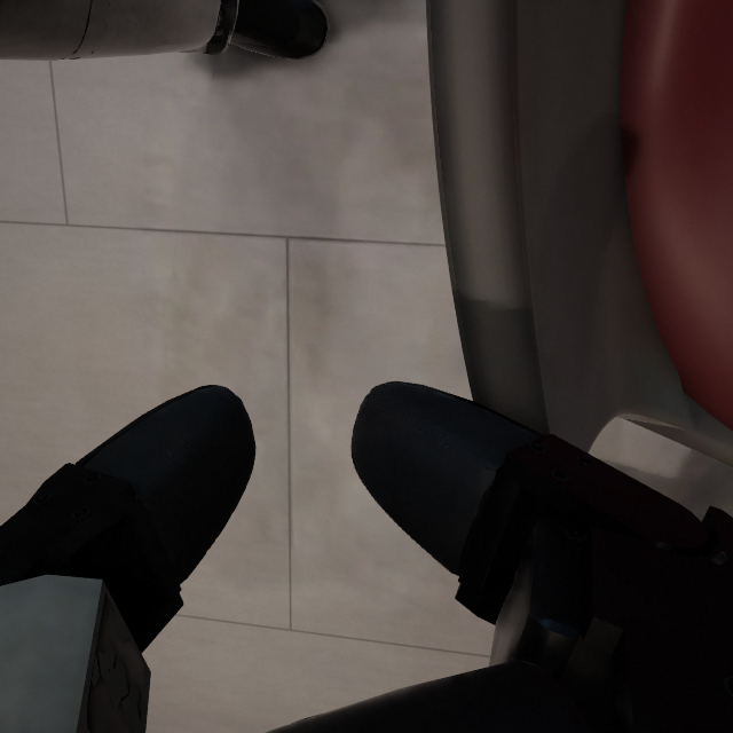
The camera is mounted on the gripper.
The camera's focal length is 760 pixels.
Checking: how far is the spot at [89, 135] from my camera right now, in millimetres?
That's 957 mm.
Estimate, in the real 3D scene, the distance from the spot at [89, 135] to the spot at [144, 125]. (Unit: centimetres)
It's about 7.6 cm.
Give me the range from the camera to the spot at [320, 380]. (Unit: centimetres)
About 101.5 cm.
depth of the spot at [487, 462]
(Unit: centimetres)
Close to 11.0 cm.
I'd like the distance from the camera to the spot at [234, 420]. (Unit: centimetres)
Estimated at 13.0 cm.
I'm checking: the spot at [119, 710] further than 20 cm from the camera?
No
